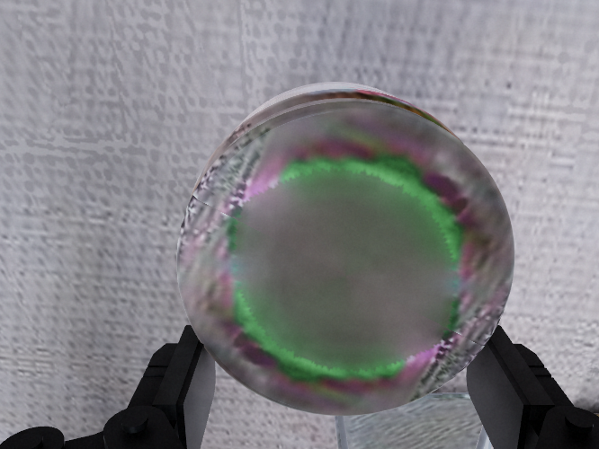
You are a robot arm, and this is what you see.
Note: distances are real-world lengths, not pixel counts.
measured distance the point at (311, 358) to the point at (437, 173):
56 mm
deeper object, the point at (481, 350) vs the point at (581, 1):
the point at (581, 1)
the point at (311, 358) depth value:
136 mm
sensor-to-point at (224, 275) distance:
130 mm
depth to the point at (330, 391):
139 mm
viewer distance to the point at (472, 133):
282 mm
